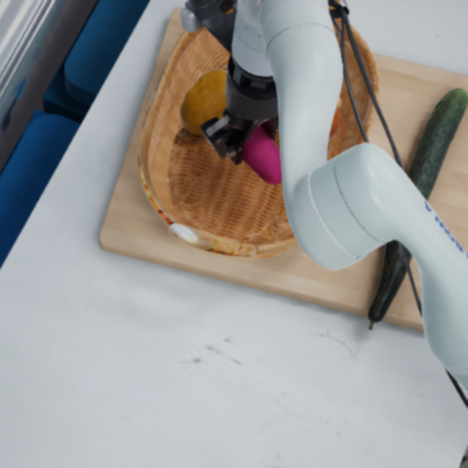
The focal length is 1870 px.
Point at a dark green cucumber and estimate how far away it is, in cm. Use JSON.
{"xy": [433, 138], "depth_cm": 229.3}
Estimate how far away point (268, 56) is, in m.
1.817
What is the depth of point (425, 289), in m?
1.746
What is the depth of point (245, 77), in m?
2.059
